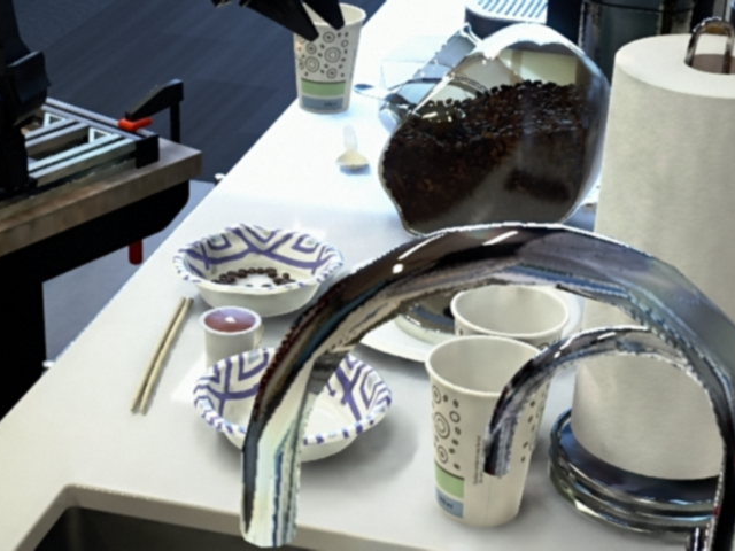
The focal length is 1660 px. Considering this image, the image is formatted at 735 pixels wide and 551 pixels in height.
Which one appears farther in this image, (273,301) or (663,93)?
(273,301)

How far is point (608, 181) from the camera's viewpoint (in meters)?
1.118

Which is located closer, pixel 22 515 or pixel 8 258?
pixel 22 515

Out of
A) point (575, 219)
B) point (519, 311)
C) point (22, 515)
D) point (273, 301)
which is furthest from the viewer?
point (575, 219)

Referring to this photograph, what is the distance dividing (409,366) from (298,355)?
2.223 feet

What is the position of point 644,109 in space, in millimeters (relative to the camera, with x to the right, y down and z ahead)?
(178, -106, 1066)

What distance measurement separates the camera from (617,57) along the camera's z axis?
1.101 m

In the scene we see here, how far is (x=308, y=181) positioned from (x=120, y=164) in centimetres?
34.6

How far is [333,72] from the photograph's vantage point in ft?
6.268

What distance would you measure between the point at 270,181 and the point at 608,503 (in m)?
0.681

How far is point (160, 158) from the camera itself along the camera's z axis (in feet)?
6.731

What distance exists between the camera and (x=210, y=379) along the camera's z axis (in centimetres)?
128.0

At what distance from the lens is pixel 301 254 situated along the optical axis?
1524mm

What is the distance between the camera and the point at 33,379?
1.976 m

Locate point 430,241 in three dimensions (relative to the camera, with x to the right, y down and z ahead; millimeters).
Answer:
(26, -14, 694)

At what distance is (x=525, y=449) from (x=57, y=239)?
919mm

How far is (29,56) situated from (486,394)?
2.809ft

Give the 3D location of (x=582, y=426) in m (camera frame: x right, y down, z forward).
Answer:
(0.154, 0.108, 1.193)

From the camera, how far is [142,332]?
1422 mm

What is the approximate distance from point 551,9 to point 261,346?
915mm

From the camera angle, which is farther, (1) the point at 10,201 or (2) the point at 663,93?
(1) the point at 10,201

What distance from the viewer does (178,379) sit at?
4.428ft

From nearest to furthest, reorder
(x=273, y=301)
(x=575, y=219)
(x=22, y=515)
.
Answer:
(x=22, y=515) < (x=273, y=301) < (x=575, y=219)
